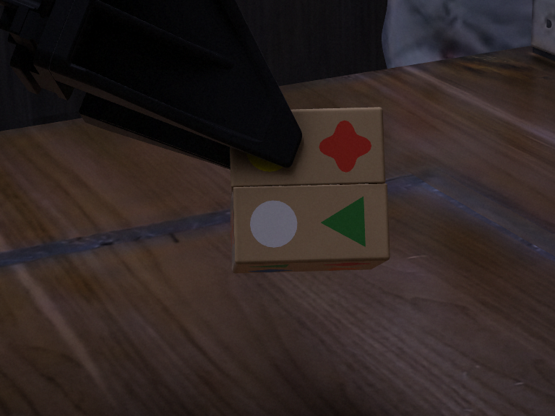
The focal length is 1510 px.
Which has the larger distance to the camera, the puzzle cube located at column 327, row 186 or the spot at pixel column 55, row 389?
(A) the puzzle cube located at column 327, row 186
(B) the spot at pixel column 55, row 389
(B) the spot at pixel column 55, row 389
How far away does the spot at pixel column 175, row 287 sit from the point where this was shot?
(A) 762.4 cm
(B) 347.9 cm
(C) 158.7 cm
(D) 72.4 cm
(D) 72.4 cm
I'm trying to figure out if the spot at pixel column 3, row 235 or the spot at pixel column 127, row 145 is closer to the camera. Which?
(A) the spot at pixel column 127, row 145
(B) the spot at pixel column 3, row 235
(B) the spot at pixel column 3, row 235
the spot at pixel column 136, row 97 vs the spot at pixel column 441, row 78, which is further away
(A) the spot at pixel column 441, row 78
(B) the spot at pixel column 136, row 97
(A) the spot at pixel column 441, row 78
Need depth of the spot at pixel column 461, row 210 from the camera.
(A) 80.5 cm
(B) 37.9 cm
(A) 80.5 cm
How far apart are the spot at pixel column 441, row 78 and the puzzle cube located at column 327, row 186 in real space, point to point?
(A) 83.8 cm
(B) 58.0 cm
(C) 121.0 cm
(B) 58.0 cm
